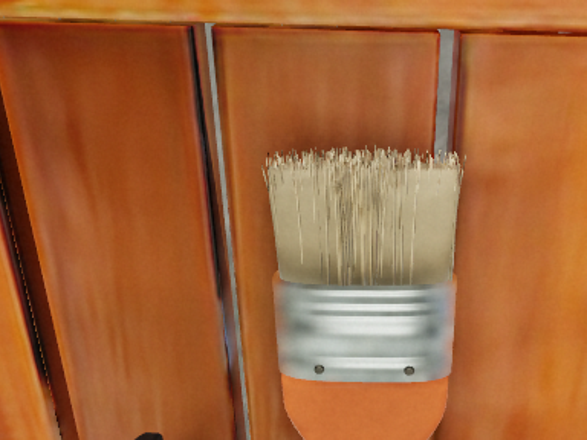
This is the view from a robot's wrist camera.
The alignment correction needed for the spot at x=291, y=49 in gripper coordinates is 0.015 m to the left and 0.061 m up.
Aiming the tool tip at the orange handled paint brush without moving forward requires 0.005 m to the left and 0.011 m up.
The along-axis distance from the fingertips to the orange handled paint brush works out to 0.025 m.
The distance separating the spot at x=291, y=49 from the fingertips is 0.073 m.
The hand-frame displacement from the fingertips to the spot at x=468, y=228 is 0.019 m to the right, 0.027 m up and 0.037 m forward.
